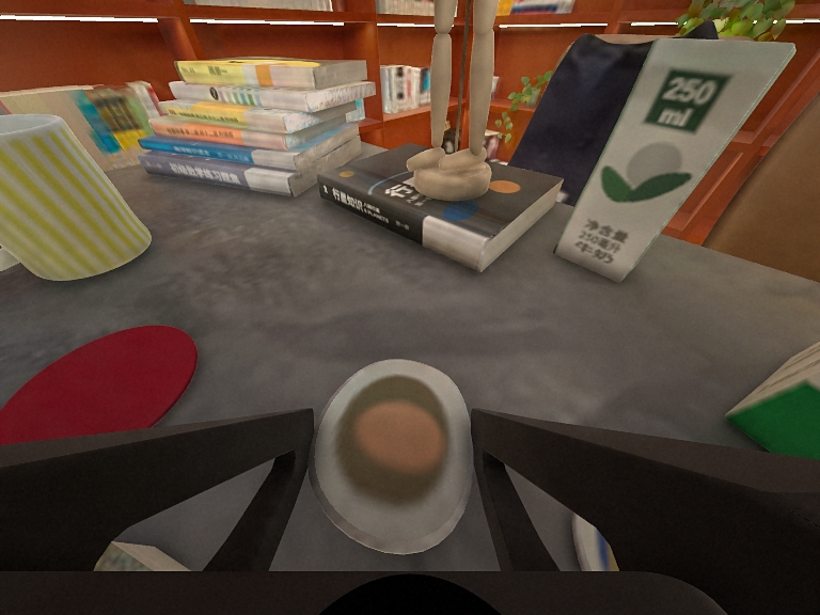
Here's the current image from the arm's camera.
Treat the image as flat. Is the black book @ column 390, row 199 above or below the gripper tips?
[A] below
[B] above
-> [B] above
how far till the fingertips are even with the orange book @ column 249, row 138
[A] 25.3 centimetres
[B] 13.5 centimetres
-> [A] 25.3 centimetres
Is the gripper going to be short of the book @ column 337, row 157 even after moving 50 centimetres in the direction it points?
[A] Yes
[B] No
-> [B] No
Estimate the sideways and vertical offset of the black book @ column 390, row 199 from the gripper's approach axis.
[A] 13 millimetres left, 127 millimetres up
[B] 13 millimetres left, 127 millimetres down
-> [A] 13 millimetres left, 127 millimetres up
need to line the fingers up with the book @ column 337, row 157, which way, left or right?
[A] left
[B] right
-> [A] left
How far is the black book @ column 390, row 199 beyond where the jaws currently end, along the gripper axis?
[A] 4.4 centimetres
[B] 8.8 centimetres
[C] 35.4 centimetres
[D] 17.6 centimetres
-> [D] 17.6 centimetres
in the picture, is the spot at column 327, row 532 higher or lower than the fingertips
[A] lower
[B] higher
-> [A] lower
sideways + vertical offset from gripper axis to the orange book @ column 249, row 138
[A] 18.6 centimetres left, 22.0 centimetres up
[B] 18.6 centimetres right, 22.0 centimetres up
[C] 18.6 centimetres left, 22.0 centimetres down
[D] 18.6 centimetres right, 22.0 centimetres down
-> [A] 18.6 centimetres left, 22.0 centimetres up
